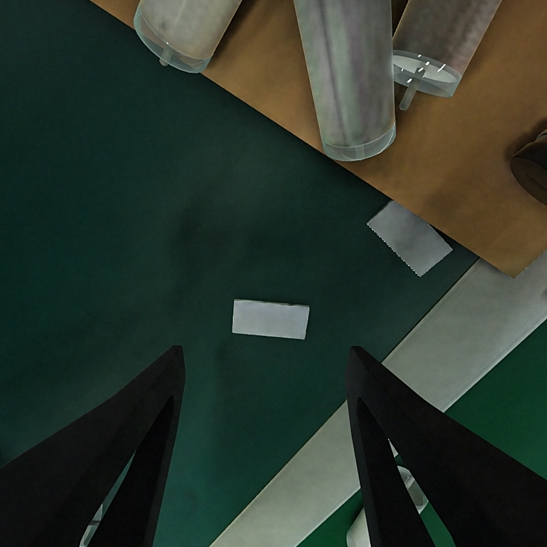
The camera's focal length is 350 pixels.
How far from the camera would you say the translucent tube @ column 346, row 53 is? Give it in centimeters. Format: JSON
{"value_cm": 7.8}
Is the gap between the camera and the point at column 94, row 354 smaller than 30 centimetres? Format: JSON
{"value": true}
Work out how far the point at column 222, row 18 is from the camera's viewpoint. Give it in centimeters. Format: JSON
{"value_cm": 8.5}
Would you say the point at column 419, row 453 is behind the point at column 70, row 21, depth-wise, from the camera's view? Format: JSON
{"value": false}
